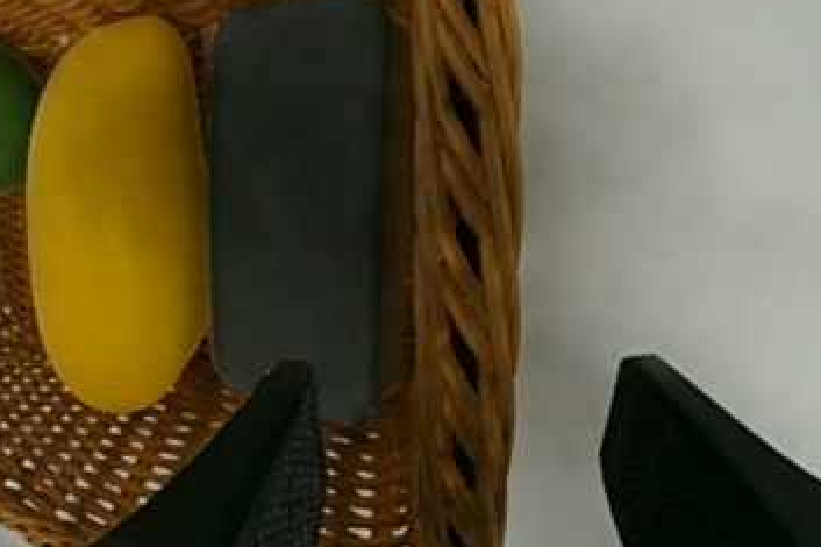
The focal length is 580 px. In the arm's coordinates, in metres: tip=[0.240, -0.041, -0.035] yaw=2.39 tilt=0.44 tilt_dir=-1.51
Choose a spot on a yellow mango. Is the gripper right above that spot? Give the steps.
Yellow mango: pixel (115, 140)
Where the gripper would land: (474, 400)
Gap right in the image ≈ -0.098 m
Gap up in the image ≈ 0.044 m
Image right, in the arm's axes = (cos(yaw), sin(yaw)) = (cos(2.39), sin(2.39)) = (-0.731, 0.683)
Image up, in the arm's axes = (-sin(yaw), cos(yaw)) = (-0.683, -0.731)
Move = gap right · image right + gap up · image up = -0.098 · (-0.731, 0.683) + 0.044 · (-0.683, -0.731) = (0.042, -0.099) m
Goal = tip + move = (0.240, -0.041) + (0.042, -0.099) = (0.282, -0.140) m
Length of the move = √(0.042² + (-0.099)²) = 0.108 m
Lined up (within 0.02 m)? 0.108 ≥ 0.02, so no
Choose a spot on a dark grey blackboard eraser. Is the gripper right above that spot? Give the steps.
Dark grey blackboard eraser: pixel (296, 196)
Where the gripper would land: (474, 400)
Gap right in the image ≈ -0.053 m
Gap up in the image ≈ 0.030 m
Image right, in the arm's axes = (cos(yaw), sin(yaw)) = (cos(2.39), sin(2.39)) = (-0.731, 0.683)
Image up, in the arm's axes = (-sin(yaw), cos(yaw)) = (-0.683, -0.731)
Move = gap right · image right + gap up · image up = -0.053 · (-0.731, 0.683) + 0.030 · (-0.683, -0.731) = (0.018, -0.058) m
Goal = tip + move = (0.240, -0.041) + (0.018, -0.058) = (0.258, -0.099) m
Length of the move = √(0.018² + (-0.058)²) = 0.061 m
Lined up (within 0.02 m)? 0.061 ≥ 0.02, so no
